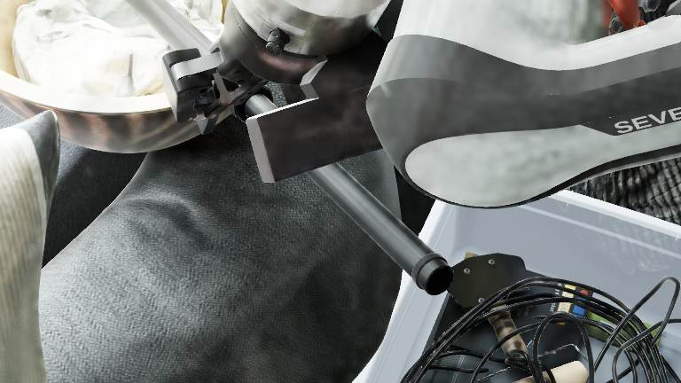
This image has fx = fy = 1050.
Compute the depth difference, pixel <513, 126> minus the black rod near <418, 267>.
Roughly -125mm.
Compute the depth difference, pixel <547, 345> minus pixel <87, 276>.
Roughly 359mm.
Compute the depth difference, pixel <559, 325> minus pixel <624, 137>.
Roughly 783mm.
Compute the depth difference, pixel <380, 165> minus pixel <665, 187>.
Roughly -214mm.
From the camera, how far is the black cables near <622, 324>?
Roughly 1060mm.
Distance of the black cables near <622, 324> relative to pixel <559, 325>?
Roughly 147mm.
